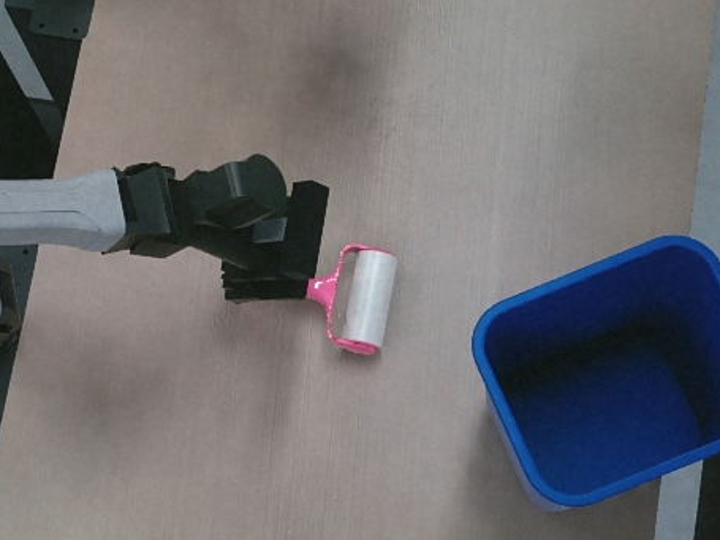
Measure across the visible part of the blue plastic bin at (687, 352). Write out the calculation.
Physical span ≈ 19.9 cm
Edge pixels: (582, 267), (666, 473)
Apparent span = √((666 - 582)² + (473 - 267)²) = 222 px
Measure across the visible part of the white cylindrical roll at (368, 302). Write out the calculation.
Physical span ≈ 10.3 cm
Edge pixels: (360, 344), (379, 250)
Apparent span = √((379 - 360)² + (344 - 250)²) = 96 px
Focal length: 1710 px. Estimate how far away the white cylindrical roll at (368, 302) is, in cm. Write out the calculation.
Depth = focal length · physical span / apparent span = 1710 · 10.3 / 96 = 183.5 cm
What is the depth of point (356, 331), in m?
1.78
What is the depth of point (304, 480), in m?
1.78
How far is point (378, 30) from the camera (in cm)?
190.8
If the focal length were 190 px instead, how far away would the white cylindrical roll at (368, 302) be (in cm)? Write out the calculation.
Depth = focal length · physical span / apparent span = 190 · 10.3 / 96 = 20.4 cm
